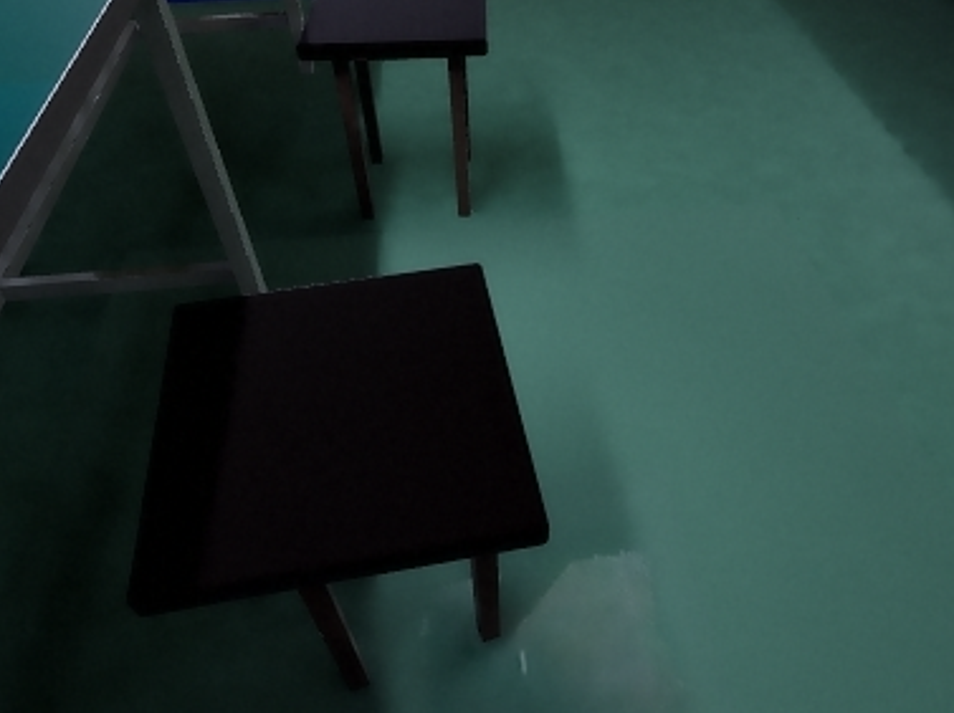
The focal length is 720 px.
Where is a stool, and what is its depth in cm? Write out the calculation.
Location: (355, 413)
Edges: (139, 515), (533, 460)
Size in the image = sqrt((533 - 139)^2 + (515 - 460)^2) = 398 px
Real size: about 37.7 cm
Distance = focal length * real size / size in the image = 720 * 37.7 / 398 = 68.2 cm
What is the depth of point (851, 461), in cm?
130.8
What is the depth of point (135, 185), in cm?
193.2
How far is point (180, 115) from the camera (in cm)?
116.2
